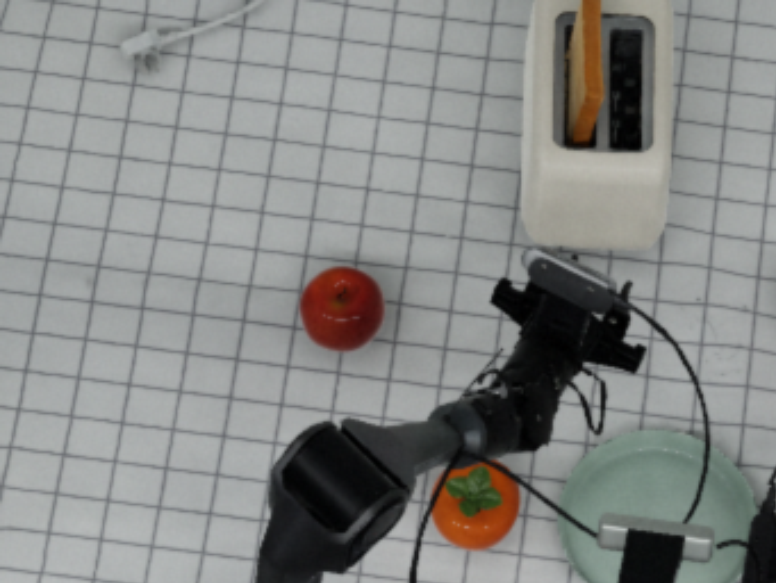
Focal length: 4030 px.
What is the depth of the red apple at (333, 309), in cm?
370.2
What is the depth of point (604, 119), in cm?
369.1
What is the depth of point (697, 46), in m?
3.914
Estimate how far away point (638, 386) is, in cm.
375.4
